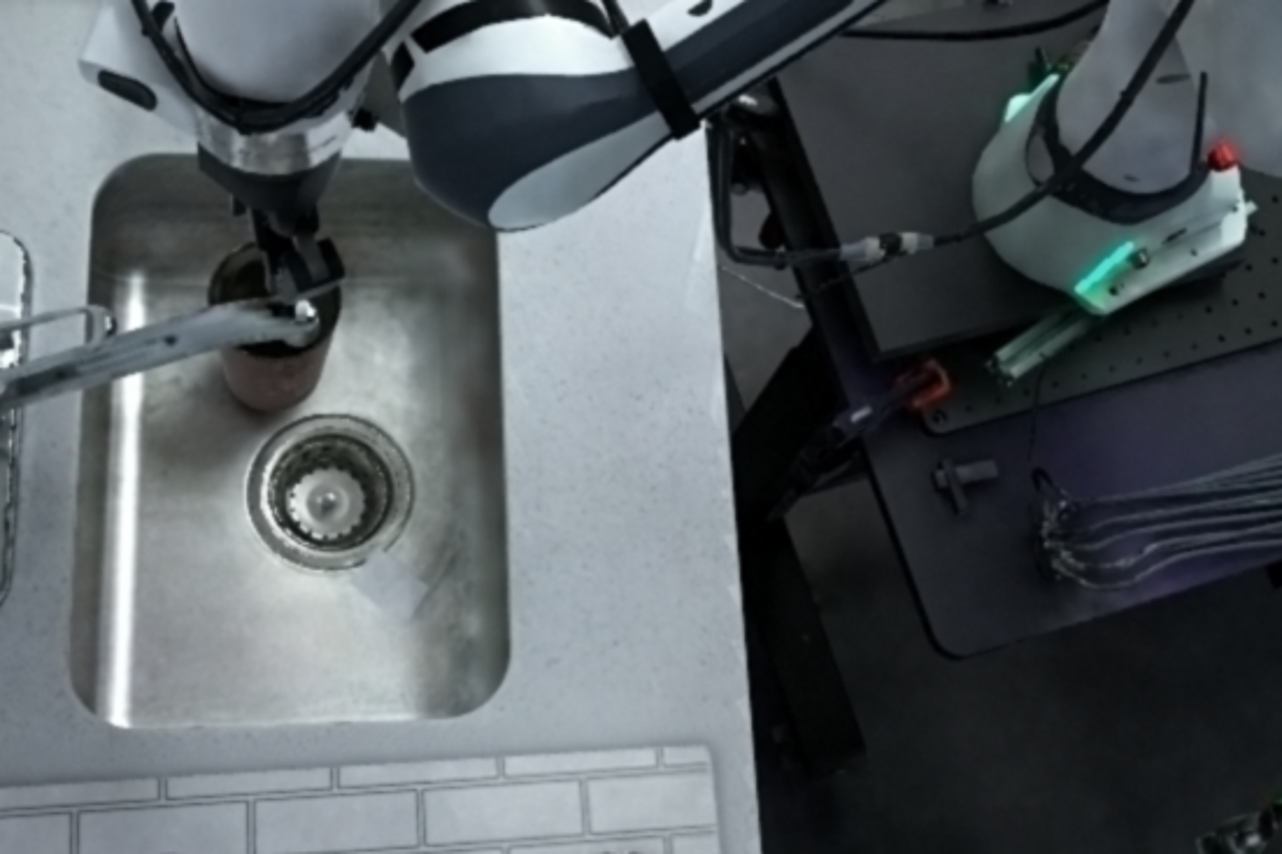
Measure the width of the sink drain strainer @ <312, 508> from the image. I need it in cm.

8

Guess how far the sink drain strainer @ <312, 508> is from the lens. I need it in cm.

141

